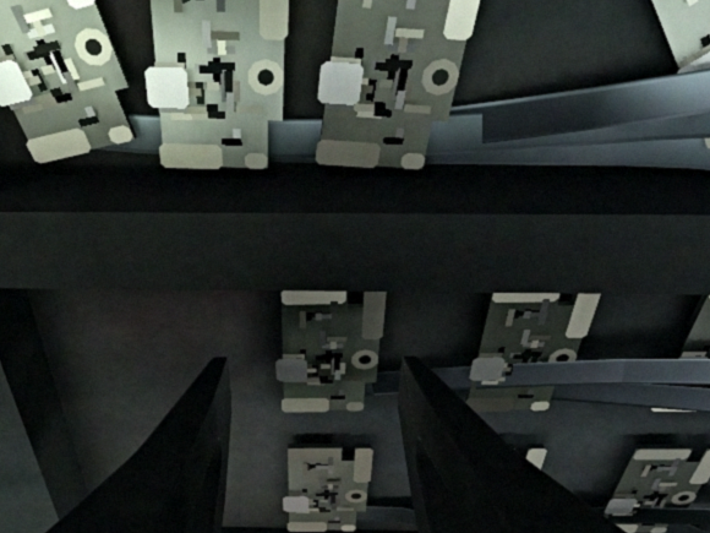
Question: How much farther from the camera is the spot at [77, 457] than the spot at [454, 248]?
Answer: 46 mm

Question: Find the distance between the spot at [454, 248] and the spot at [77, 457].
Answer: 116 mm

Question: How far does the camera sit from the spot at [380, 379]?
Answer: 122 mm

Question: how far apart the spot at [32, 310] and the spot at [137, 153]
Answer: 47 mm

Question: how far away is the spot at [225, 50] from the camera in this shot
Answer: 71 mm

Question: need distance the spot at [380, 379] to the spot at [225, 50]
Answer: 80 mm

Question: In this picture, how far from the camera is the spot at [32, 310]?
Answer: 101 mm

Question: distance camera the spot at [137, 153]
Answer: 83 mm

